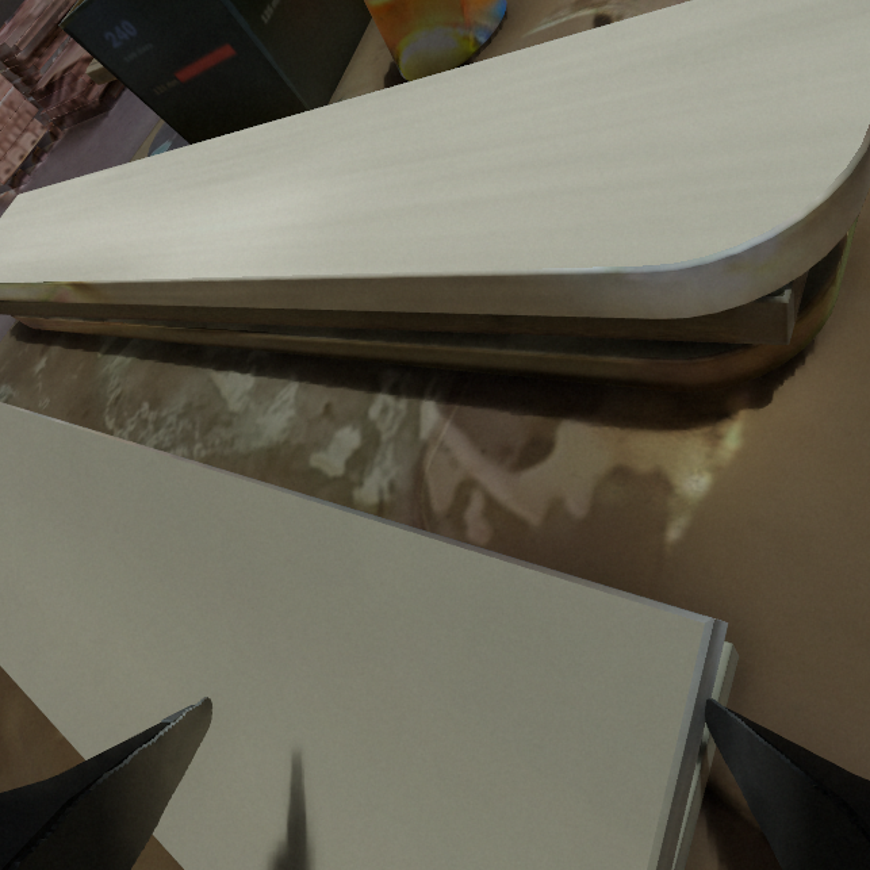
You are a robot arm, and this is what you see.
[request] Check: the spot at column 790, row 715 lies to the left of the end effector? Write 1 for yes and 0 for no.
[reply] 0
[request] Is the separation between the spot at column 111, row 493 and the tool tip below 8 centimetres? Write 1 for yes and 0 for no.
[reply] 0
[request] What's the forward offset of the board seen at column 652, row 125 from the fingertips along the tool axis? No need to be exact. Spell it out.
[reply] six centimetres
